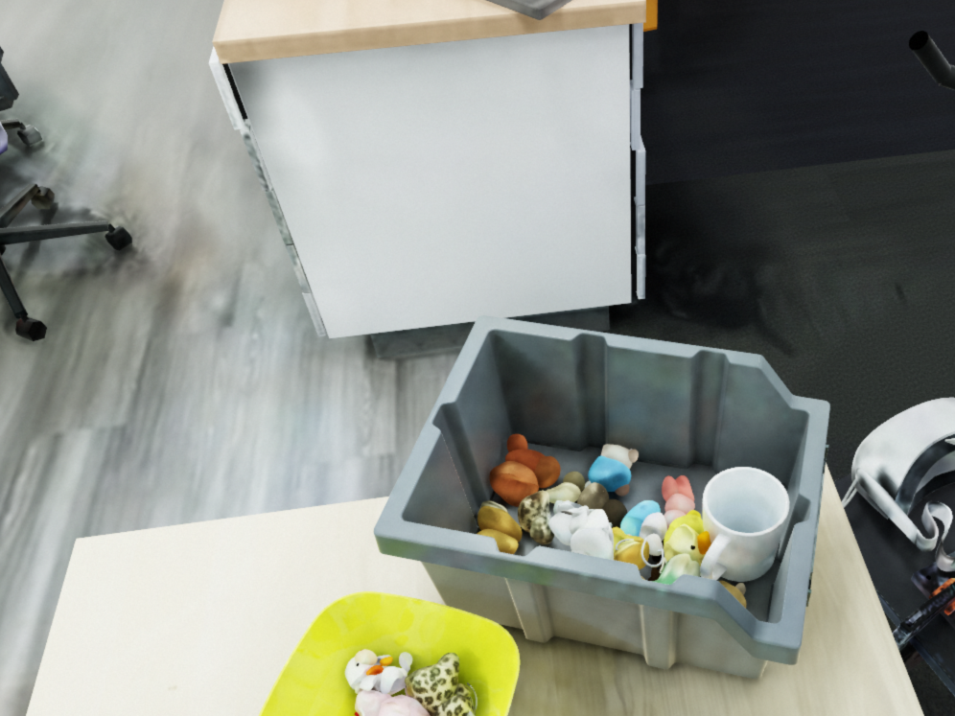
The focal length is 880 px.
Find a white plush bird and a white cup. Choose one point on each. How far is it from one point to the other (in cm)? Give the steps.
White plush bird: at (358, 674), depth ≈ 78.1 cm
White cup: at (751, 496), depth ≈ 86.7 cm
Gap in the image plane ≈ 39.2 cm
Depth gap = 86.7 − 78.1 = 8.6 cm
Total distance = √(gap in the image plane² + depth gap²) = √(39.2² + 8.6²) = 40.1 cm
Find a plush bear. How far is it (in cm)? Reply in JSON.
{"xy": [609, 475], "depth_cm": 91.0}
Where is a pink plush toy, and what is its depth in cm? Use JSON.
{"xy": [403, 711], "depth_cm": 76.0}
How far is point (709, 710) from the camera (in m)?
0.80
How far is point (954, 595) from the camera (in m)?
0.95
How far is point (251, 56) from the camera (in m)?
1.66
